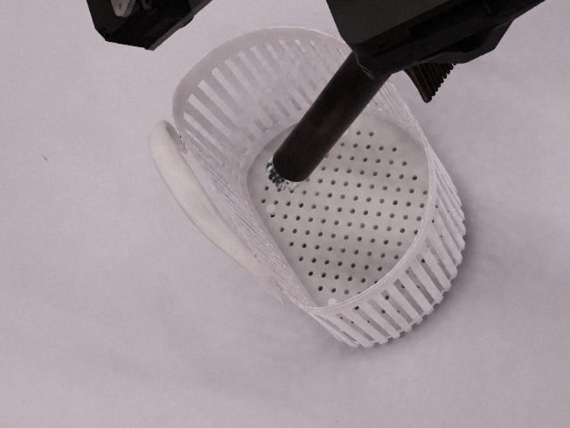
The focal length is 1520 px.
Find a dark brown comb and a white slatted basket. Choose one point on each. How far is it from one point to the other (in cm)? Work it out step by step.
Dark brown comb: at (299, 154), depth ~ 66.8 cm
White slatted basket: at (252, 214), depth ~ 75.0 cm
Offset across the image ~ 3.5 cm
Depth offset = 75.0 - 66.8 = 8.2 cm
Distance = sqrt(offset across the image**2 + depth offset**2) = sqrt(3.5**2 + 8.2**2) = 8.9 cm
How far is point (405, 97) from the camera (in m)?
0.76
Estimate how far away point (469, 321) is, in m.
0.71
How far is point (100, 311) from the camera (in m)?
0.77
